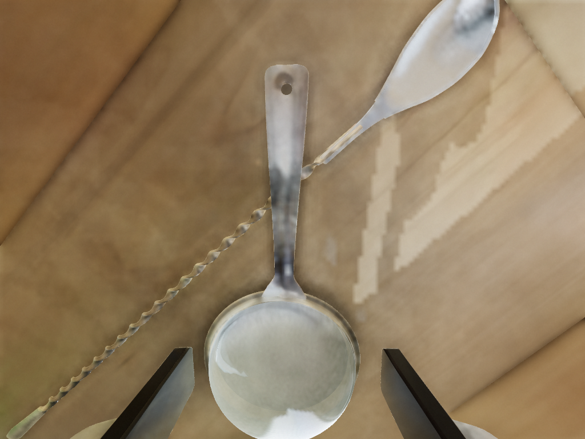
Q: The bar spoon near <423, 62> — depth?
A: 71 millimeters
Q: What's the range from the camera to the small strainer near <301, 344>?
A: 69 millimeters
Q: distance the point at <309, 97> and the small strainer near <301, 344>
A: 102 millimeters
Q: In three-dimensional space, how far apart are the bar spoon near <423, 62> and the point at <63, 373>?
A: 237 millimeters
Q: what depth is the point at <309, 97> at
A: 75 millimeters
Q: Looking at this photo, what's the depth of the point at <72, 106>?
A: 67 millimeters
